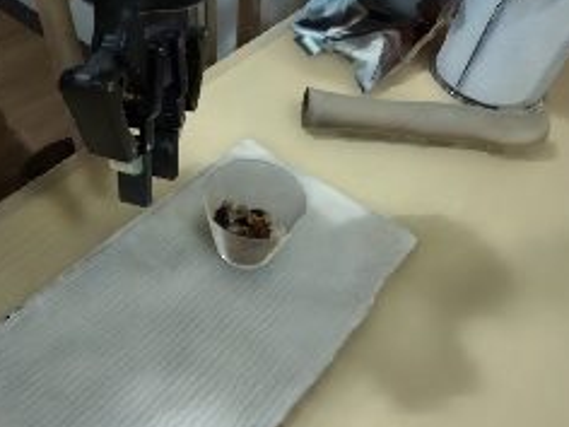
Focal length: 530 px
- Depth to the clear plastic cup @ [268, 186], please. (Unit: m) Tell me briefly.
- The camera is 0.491 m from the clear plastic cup @ [268, 186].
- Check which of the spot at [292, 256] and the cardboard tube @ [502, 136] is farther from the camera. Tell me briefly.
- That's the cardboard tube @ [502, 136].
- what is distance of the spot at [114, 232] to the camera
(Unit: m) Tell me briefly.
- 0.489 m from the camera.
